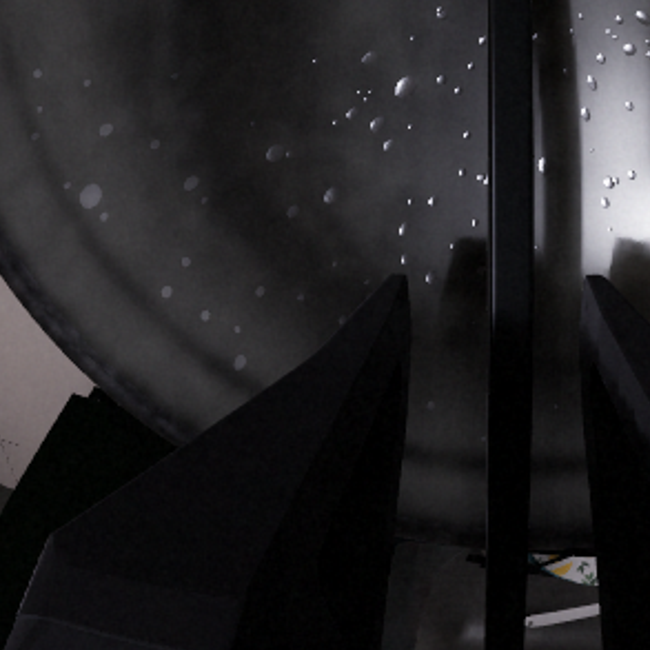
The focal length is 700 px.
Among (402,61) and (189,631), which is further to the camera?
(402,61)

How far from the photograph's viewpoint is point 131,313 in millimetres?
118

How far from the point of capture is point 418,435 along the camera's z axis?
13.2 centimetres

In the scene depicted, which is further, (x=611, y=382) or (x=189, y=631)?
(x=611, y=382)

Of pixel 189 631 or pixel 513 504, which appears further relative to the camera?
pixel 513 504

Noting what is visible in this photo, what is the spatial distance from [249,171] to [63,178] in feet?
0.125

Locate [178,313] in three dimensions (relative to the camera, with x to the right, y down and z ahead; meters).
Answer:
(-0.026, -0.001, 0.124)

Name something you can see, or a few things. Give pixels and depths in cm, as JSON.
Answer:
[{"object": "black utensil", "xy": [511, 344], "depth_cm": 10.6}]

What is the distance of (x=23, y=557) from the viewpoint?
1185 millimetres

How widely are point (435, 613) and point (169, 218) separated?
694 mm

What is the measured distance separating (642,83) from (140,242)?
0.101 metres

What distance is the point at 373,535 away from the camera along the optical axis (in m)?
0.100

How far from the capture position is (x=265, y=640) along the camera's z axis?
0.170 ft

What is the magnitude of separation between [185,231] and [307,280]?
0.026 metres

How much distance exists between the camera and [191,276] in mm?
128

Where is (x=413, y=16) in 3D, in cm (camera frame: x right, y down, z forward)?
(1.6, -5.9, 12.5)

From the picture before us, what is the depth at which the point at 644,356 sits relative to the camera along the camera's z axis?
0.254 feet

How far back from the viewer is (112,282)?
11.7 cm
